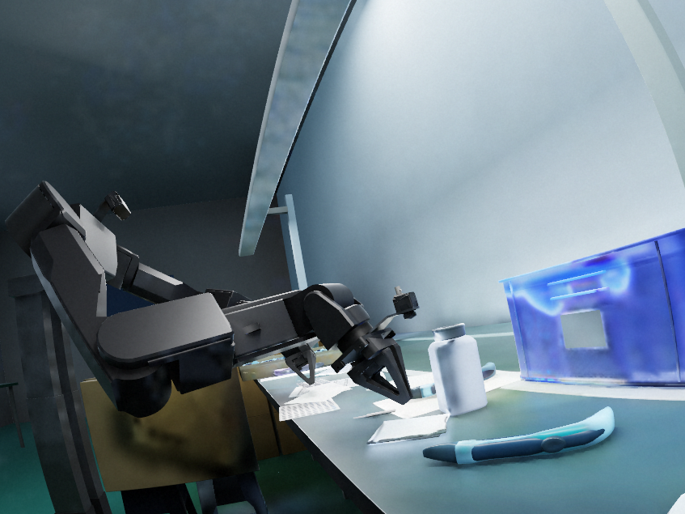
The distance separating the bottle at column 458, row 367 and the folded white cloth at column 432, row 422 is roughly 85 millimetres.
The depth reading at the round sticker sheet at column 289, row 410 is 811 millimetres.
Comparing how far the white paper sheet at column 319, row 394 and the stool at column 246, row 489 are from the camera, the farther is the stool.
